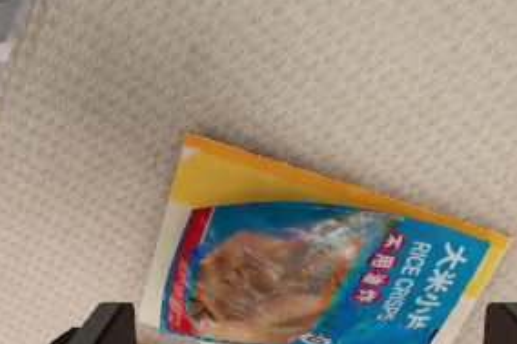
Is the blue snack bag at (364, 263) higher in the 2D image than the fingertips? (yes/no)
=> yes
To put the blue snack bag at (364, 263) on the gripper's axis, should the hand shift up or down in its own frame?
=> down
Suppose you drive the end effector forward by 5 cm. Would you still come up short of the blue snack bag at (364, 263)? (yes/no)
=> yes
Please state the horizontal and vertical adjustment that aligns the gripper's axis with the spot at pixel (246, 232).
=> left by 2 cm; down by 3 cm
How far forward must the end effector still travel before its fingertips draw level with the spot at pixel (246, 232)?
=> 12 cm
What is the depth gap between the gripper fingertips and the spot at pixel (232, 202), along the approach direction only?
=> 14 cm
